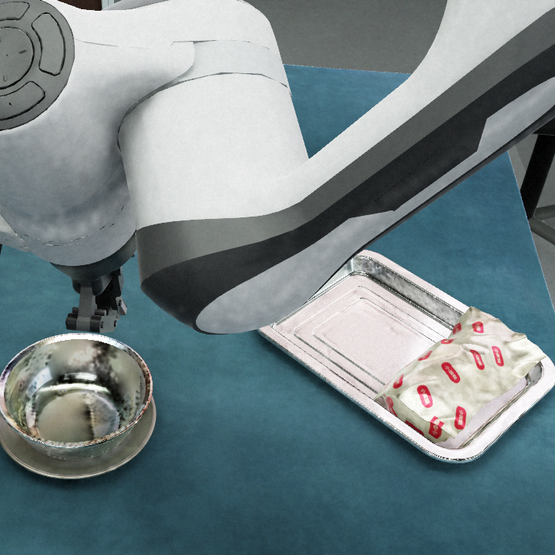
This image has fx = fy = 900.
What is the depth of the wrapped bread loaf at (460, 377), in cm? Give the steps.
Actual size ~ 6.8 cm
Opposite edges: (432, 346), (484, 404)
Size in pixels = sqrt((484 - 432)**2 + (404 - 346)**2) = 78 px
Distance from the camera = focal length * actual size / size in pixels = 900 * 6.8 / 78 = 78.5 cm
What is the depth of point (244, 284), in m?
0.42
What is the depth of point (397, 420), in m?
0.77
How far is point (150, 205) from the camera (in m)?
0.44
